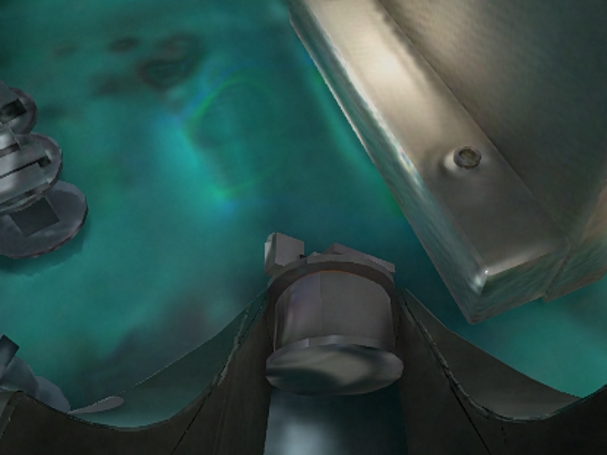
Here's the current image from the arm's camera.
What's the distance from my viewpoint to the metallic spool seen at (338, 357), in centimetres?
I'd estimate 12.5 cm.
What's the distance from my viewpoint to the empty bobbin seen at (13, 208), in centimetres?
I'd estimate 15.8 cm.
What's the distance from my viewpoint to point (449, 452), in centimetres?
I'd estimate 8.6 cm.
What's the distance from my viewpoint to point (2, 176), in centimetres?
I'd estimate 16.1 cm.
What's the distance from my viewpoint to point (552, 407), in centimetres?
I'd estimate 6.6 cm.
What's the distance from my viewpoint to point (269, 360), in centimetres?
I'd estimate 12.8 cm.
